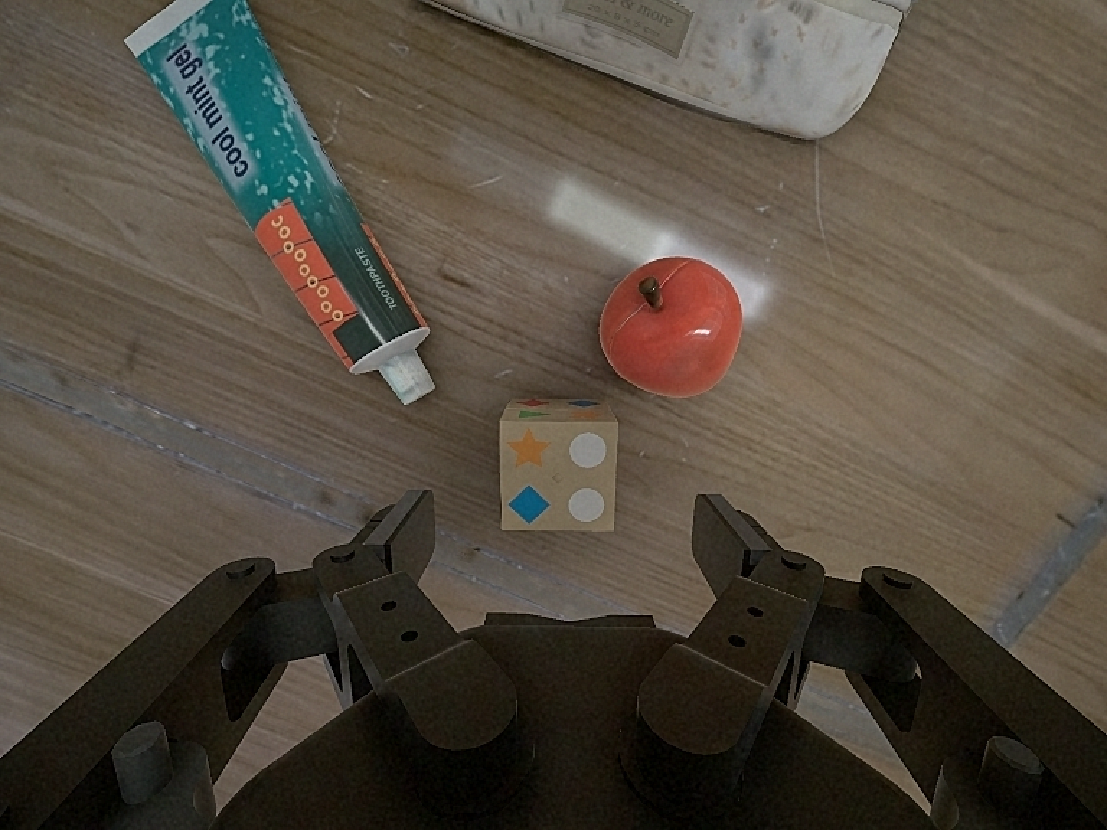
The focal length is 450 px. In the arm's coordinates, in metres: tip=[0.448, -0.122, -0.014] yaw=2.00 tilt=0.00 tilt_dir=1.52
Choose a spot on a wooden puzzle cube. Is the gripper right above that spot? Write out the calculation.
Wooden puzzle cube: at (549, 492)
Where the gripper would land: (561, 472)
Offset right in the picture ≈ -0.004 m
Offset up in the picture ≈ -0.009 m
Picture right, in the arm's axes = (cos(yaw), sin(yaw)) = (cos(2.00), sin(2.00)) = (-0.416, 0.909)
Picture up, in the arm's axes = (-sin(yaw), cos(yaw)) = (-0.909, -0.416)
Move = offset right × picture right + offset up × picture up = -0.004 × (-0.416, 0.909) + (-0.009) × (-0.909, -0.416) = (0.010, 0.000) m
Target = tip + move = (0.448, -0.122) + (0.010, 0.000) = (0.458, -0.122) m
Length of the move = √(0.010² + 0.000²) = 0.010 m
Lined up (within 0.02 m)? 0.010 < 0.02, so yes
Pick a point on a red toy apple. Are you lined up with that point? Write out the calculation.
Red toy apple: at (698, 320)
Where the gripper would land: (561, 472)
Offset right in the picture ≈ 0.048 m
Offset up in the picture ≈ 0.063 m
Picture right, in the arm's axes = (cos(yaw), sin(yaw)) = (cos(2.00), sin(2.00)) = (-0.416, 0.909)
Picture up, in the arm's axes = (-sin(yaw), cos(yaw)) = (-0.909, -0.416)
Move = offset right × picture right + offset up × picture up = 0.048 × (-0.416, 0.909) + 0.063 × (-0.909, -0.416) = (-0.077, 0.017) m
Target = tip + move = (0.448, -0.122) + (-0.077, 0.017) = (0.371, -0.105) m
Length of the move = √((-0.077)² + 0.017²) = 0.079 m
Lined up (within 0.02 m)? 0.079 ≥ 0.02, so no
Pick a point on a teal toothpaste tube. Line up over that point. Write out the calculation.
Teal toothpaste tube: at (303, 229)
Where the gripper would land: (561, 472)
Offset right in the picture ≈ -0.103 m
Offset up in the picture ≈ 0.094 m
Picture right, in the arm's axes = (cos(yaw), sin(yaw)) = (cos(2.00), sin(2.00)) = (-0.416, 0.909)
Picture up, in the arm's axes = (-sin(yaw), cos(yaw)) = (-0.909, -0.416)
Move = offset right × picture right + offset up × picture up = -0.103 × (-0.416, 0.909) + 0.094 × (-0.909, -0.416) = (-0.043, -0.133) m
Target = tip + move = (0.448, -0.122) + (-0.043, -0.133) = (0.405, -0.255) m
Length of the move = √((-0.043)² + (-0.133)²) = 0.140 m
Lined up before the move (within 0.02 m)? 0.140 ≥ 0.02, so no
